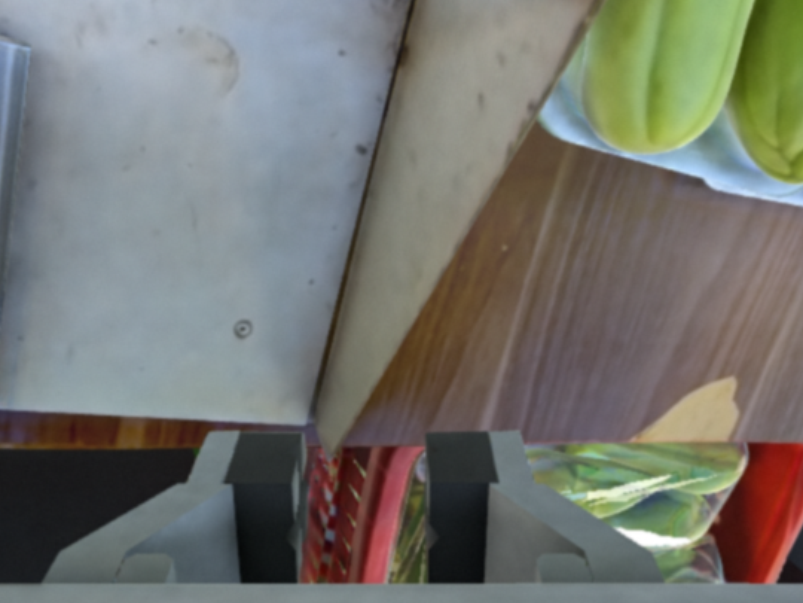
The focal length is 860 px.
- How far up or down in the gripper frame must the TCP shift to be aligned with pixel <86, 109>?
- Up 2.8 centimetres
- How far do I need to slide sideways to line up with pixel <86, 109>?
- Left 10.4 centimetres
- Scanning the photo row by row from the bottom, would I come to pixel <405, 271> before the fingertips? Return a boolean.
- False
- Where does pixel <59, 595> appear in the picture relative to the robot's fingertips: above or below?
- Below
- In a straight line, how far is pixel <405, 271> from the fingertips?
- 18.9 centimetres
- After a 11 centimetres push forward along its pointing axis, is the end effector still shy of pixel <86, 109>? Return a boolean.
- True
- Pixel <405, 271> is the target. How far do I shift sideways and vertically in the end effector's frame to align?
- Right 0.9 centimetres, then down 3.0 centimetres
